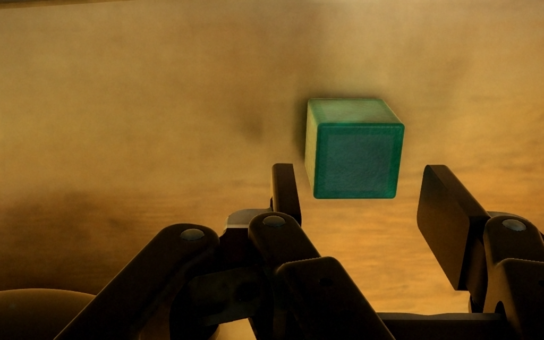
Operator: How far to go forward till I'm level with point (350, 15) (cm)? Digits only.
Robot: 3.7
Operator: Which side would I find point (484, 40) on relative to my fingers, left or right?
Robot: right
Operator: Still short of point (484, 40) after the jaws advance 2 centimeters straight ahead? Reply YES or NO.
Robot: YES
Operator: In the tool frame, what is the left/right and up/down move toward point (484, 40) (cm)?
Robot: right: 5.1, up: 4.0
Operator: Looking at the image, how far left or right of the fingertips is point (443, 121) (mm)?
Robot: right: 41
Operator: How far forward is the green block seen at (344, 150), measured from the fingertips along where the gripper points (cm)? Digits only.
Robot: 0.8
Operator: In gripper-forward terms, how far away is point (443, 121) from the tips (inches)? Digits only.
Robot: 1.5
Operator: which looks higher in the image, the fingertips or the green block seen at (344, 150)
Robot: the green block seen at (344, 150)
